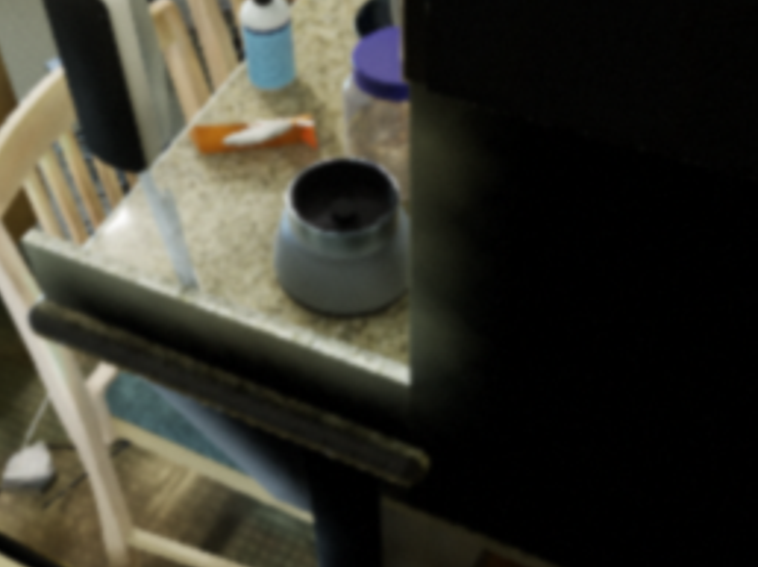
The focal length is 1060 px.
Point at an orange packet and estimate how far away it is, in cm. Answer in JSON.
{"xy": [213, 142], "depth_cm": 137.9}
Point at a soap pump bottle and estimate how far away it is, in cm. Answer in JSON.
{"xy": [277, 69], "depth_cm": 144.7}
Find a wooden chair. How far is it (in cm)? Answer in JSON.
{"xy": [1, 180], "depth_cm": 132.4}
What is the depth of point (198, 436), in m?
1.506
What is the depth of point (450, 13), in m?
0.676
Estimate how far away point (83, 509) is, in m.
2.141
